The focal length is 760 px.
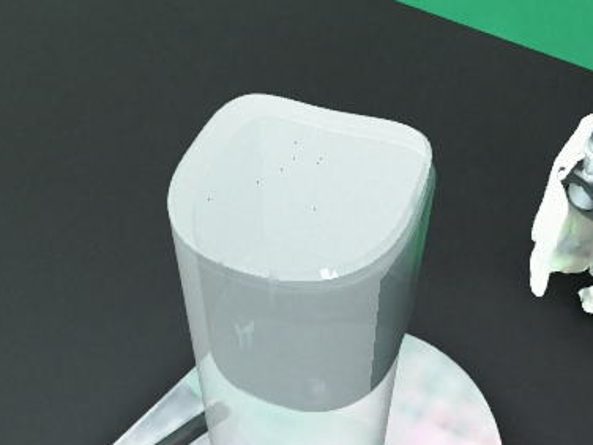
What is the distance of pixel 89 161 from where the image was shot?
1.853ft

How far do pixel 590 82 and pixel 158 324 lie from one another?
1.315 feet

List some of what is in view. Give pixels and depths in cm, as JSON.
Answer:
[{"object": "translucent tank", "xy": [322, 276], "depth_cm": 20.4}]

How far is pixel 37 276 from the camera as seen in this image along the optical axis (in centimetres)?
48.7

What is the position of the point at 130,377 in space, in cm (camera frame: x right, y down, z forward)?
(-9.6, 8.9, 43.3)

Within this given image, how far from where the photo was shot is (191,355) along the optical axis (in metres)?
0.444

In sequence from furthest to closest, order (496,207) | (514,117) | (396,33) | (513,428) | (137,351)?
(396,33) > (514,117) > (496,207) > (137,351) > (513,428)

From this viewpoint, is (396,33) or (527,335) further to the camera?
(396,33)

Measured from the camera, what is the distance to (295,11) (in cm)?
70.8

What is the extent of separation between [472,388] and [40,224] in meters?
0.306

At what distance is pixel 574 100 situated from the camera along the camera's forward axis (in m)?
0.611

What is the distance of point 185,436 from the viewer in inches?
15.51

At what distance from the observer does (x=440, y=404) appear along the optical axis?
1.295 ft

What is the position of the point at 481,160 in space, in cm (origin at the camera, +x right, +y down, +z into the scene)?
(13.5, -4.5, 56.3)

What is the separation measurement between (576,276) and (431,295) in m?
0.093

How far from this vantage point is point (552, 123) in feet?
1.939

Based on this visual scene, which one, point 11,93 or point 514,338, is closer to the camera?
point 514,338

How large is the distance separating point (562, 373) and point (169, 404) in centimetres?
22.1
